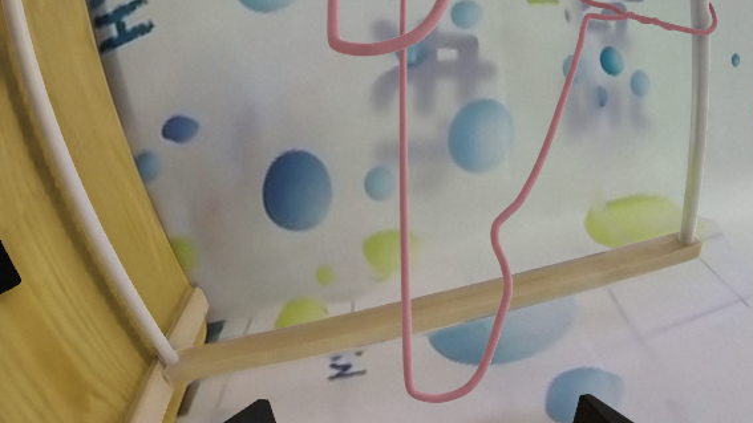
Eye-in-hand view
the pink wire hanger seen at (x=357, y=48) forward separation from the gripper tips along the gripper's pointing direction = 0.03 metres.
the spot at pixel (x=166, y=369) camera depth = 0.29 metres.
remaining gripper advance to the spot at pixel (x=610, y=268) = 0.18 metres.
jaw tip to the spot at pixel (x=35, y=109) distance = 0.28 metres.
lateral gap from the jaws to the spot at pixel (x=166, y=369) = Left: 0.20 metres.
lateral correction for the pink wire hanger seen at (x=357, y=48) = Left.
the spot at pixel (x=610, y=268) lateral side relative to the gripper = Right.
